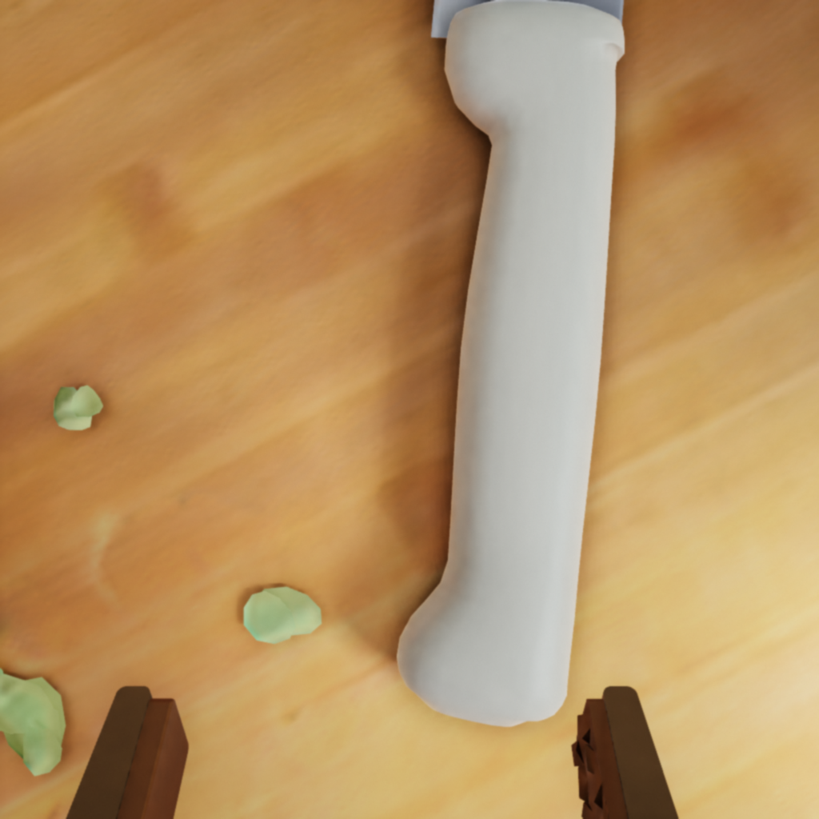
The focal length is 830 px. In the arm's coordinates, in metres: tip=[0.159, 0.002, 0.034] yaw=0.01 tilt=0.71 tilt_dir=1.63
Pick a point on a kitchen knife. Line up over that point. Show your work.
Kitchen knife: pixel (493, 597)
Going straight down, the gripper lands at: (399, 628)
Error right in the picture ~ 0.017 m
Error up in the picture ~ 0.010 m
Picture right, in the arm's axes = (cos(yaw), sin(yaw)) = (cos(0.01), sin(0.01)) = (1.000, 0.010)
Picture up, in the arm's axes = (-sin(yaw), cos(yaw)) = (-0.010, 1.000)
Move = error right * picture right + error up * picture up = 0.017 * (1.000, 0.010) + 0.010 * (-0.010, 1.000) = (0.017, 0.010) m
New position = tip + move = (0.159, 0.002) + (0.017, 0.010) = (0.176, 0.012) m
Distance to move = sqrt(0.017**2 + 0.010**2) = 0.01972 m
Lined up to begin with (within 0.02 m)? 0.01972 < 0.02, so yes
